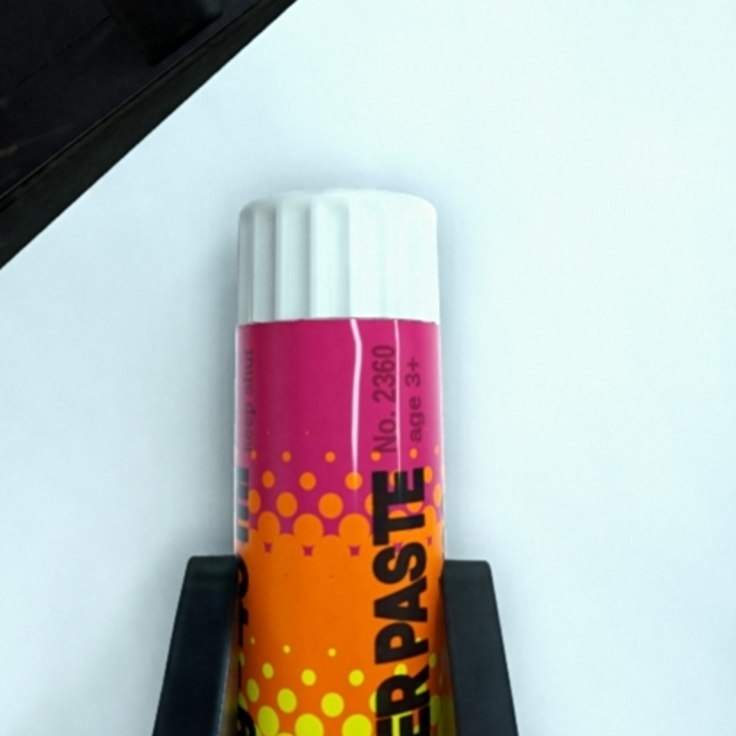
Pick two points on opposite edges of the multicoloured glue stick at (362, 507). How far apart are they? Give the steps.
Real size ≈ 2.8 cm
Edges: (234, 507), (445, 507)
Size in the image = 445 - 234 = 211 px
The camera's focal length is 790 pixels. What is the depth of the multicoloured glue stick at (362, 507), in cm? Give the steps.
Depth = focal length · real size / size in the image = 790 · 2.8 / 211 = 10.5 cm
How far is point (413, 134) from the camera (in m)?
0.136
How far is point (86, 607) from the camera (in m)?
0.126
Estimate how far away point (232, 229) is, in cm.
13.4
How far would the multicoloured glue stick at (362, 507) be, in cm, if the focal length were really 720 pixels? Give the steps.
Depth = focal length · real size / size in the image = 720 · 2.8 / 211 = 9.6 cm
